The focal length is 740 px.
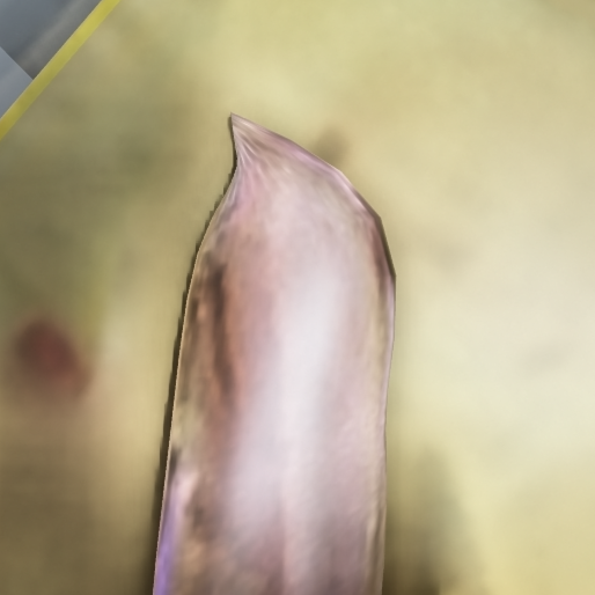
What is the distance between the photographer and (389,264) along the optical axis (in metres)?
0.112

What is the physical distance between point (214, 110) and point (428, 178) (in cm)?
3.5

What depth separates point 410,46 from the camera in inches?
4.51

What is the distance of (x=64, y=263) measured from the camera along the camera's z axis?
0.118 m

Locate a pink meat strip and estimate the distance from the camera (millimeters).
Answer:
(302, 396), 107 millimeters

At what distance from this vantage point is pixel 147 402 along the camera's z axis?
119 millimetres

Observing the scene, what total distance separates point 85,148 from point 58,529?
62mm

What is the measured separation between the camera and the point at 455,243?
11.6 cm

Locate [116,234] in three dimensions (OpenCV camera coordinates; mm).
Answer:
(-29, -10, 118)

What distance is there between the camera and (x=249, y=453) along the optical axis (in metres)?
0.106

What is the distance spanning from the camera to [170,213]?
0.384 ft

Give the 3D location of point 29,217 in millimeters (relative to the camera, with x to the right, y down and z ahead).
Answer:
(-43, -13, 118)

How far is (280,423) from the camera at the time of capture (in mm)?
107

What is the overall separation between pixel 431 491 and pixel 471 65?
67 millimetres
